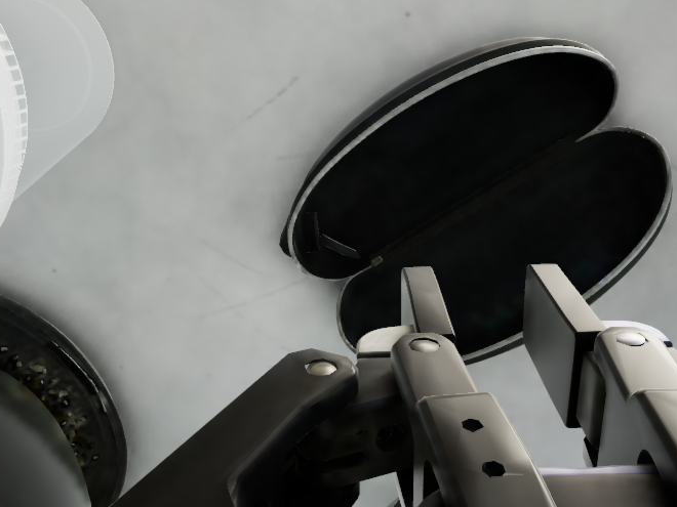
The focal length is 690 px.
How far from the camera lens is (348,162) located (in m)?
0.32

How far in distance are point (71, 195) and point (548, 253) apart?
0.762 feet

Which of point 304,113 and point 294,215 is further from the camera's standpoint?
point 304,113

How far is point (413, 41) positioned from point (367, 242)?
9.6cm

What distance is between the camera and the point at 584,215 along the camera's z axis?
319 mm

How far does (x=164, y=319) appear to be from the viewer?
14.34 inches

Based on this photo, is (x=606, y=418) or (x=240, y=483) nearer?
(x=240, y=483)

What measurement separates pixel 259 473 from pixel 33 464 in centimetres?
21.5

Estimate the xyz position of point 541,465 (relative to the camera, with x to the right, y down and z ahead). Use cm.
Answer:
(11.5, 12.1, 39.1)

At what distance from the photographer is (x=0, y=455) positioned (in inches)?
10.22

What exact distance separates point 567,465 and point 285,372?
1.066 feet

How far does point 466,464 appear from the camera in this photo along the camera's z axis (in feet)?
0.28

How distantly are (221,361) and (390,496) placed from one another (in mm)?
128

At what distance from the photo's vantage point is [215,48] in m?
0.31

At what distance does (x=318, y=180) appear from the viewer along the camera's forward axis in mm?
281

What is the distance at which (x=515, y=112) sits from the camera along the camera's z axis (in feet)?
1.04

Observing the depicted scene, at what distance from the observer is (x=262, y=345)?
0.37 meters

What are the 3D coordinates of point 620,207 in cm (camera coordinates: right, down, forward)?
(12.8, -2.1, 31.0)

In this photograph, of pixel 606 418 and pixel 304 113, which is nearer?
pixel 606 418

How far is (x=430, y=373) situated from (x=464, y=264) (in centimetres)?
22.4

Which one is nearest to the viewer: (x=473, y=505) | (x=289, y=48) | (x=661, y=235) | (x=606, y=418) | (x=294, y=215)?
(x=473, y=505)

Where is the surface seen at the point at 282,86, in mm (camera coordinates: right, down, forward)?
(-26, -78, 320)

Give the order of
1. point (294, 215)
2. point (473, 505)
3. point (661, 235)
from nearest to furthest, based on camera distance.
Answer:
point (473, 505) → point (294, 215) → point (661, 235)
